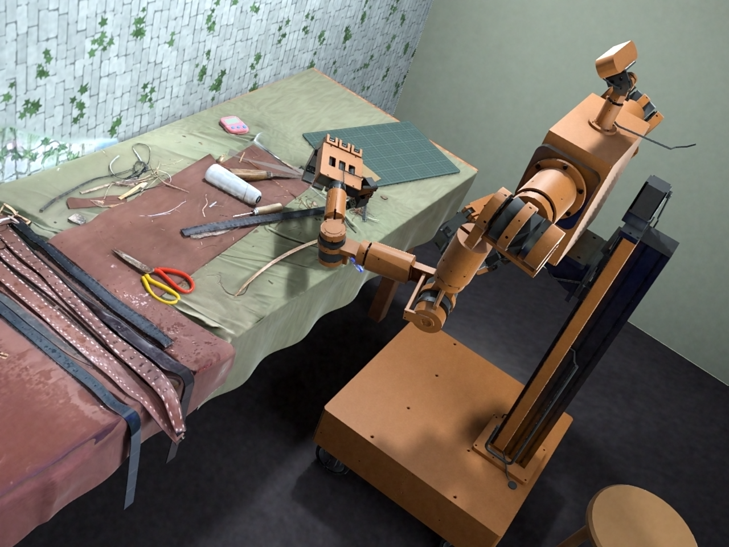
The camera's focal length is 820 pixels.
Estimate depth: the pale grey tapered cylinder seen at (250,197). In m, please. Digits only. 2.24
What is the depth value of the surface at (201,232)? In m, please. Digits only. 2.11
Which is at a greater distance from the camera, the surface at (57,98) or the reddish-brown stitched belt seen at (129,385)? surface at (57,98)
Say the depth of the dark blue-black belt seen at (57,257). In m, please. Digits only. 1.90
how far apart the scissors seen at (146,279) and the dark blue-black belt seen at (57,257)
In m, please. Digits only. 0.21
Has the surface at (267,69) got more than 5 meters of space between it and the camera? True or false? False
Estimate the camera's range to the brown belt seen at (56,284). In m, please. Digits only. 1.84
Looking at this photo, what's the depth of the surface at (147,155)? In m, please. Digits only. 2.30
